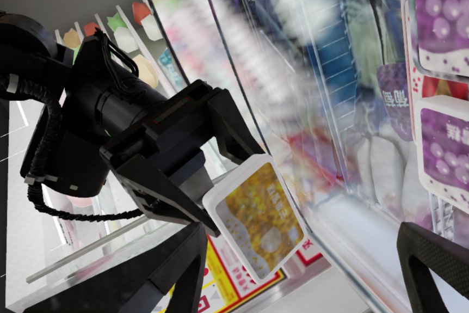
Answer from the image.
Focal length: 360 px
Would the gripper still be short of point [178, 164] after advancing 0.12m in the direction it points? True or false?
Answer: true
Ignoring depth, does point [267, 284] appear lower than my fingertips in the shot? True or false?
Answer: true
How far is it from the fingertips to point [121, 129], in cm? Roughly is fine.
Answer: 20cm
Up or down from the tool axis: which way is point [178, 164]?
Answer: down
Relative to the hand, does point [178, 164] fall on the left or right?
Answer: left
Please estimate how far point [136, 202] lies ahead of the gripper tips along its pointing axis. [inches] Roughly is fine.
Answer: 4in
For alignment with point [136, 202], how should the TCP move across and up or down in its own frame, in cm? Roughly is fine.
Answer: left: 12cm, then down: 6cm
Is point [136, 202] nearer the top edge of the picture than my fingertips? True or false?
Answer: true
